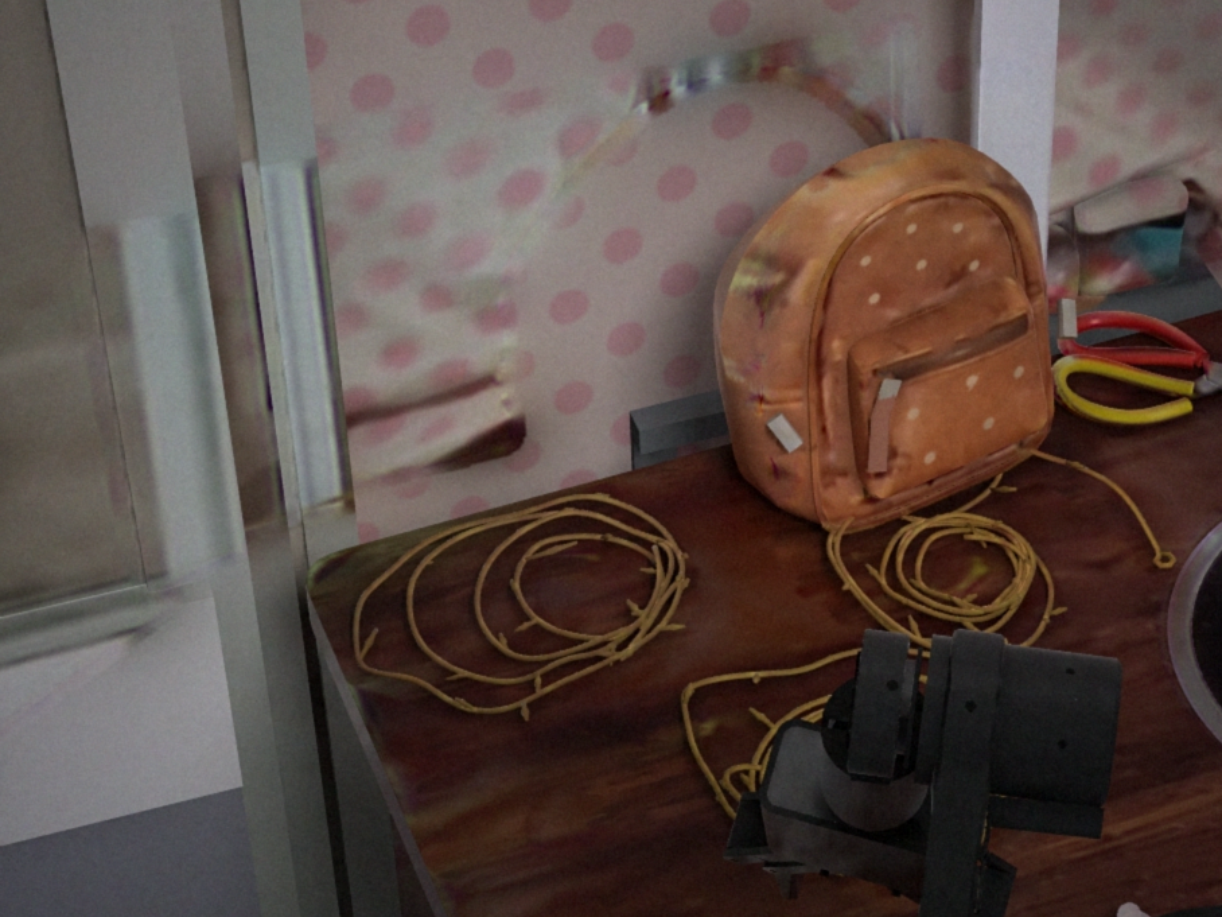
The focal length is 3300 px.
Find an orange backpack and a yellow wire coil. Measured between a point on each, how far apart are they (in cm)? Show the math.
Orange backpack: pixel (866, 271), depth ≈ 191.0 cm
Yellow wire coil: pixel (997, 606), depth ≈ 190.6 cm
Difference across the image ≈ 20.8 cm
Depth difference = 191.0 − 190.6 = 0.4 cm
Straight-line distance = √(difference across the image² + depth difference²) = √(20.8² + 0.4²) = 20.8 cm
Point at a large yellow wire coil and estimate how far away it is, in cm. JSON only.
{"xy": [684, 699], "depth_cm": 185.6}
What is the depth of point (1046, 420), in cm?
199.3
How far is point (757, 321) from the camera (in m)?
1.913
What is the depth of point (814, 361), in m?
1.914
